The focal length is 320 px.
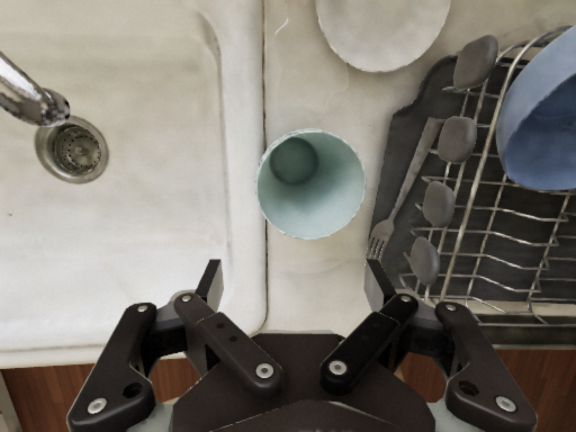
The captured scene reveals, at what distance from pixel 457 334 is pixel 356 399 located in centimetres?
5.2

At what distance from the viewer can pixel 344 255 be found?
43.9cm

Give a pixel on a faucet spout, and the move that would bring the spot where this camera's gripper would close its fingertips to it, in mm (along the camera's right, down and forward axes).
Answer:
(21, 88), offset (-165, -108, -11)

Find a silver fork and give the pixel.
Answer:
(386, 228)

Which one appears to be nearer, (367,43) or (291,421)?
(291,421)

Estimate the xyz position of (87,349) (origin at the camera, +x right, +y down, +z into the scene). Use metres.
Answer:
(-0.279, 0.185, 0.447)

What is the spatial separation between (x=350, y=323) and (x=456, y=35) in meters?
0.392

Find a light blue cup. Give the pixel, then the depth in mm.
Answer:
(320,196), 328 mm

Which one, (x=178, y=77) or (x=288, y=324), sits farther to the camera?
(x=178, y=77)

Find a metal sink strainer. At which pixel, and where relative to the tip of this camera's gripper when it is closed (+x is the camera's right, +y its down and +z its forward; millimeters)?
(75,147), offset (-379, -151, 363)

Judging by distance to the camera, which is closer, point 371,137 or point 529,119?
point 529,119

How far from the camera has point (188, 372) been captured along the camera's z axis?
1.602m

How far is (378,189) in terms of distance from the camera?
0.393 m

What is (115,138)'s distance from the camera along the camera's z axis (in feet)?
1.766

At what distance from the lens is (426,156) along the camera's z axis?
38.2 cm

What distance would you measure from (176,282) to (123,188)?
0.669 ft

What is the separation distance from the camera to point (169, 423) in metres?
0.101

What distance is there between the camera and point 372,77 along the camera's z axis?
0.366m

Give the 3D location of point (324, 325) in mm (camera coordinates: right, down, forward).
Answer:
(54, 162, 474)

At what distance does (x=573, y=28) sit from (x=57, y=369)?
6.617 feet

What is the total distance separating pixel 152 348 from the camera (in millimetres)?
141
